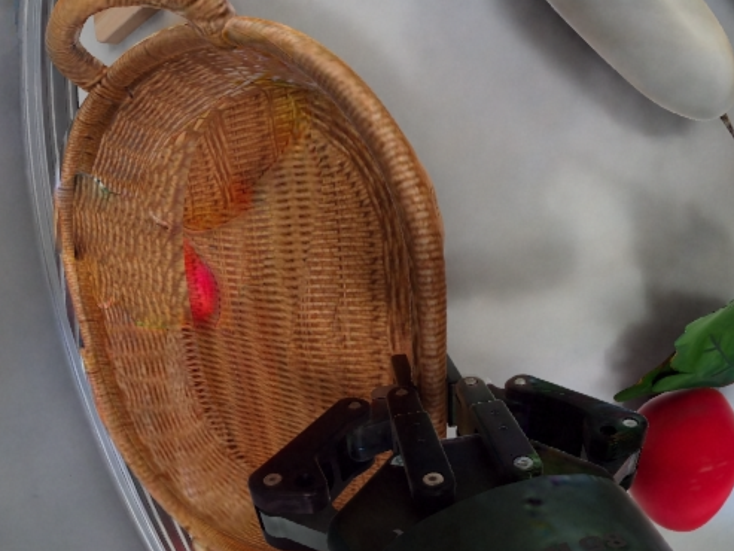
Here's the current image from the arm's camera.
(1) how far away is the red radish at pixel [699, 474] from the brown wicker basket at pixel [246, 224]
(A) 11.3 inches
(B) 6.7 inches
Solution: A
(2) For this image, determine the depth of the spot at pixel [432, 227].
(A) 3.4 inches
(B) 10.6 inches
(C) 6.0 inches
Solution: C
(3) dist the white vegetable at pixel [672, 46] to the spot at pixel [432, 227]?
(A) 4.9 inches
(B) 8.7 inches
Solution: A
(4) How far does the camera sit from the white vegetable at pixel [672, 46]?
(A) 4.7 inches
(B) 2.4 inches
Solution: A
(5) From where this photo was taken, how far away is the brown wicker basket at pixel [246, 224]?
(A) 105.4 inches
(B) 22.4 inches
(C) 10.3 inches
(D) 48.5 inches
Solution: C
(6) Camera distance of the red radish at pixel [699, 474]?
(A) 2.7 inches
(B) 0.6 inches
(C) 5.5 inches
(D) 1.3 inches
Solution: C
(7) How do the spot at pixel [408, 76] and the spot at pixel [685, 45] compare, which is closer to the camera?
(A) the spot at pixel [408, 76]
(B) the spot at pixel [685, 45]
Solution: B
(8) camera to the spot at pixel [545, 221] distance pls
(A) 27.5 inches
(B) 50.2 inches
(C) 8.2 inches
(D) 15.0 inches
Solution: C
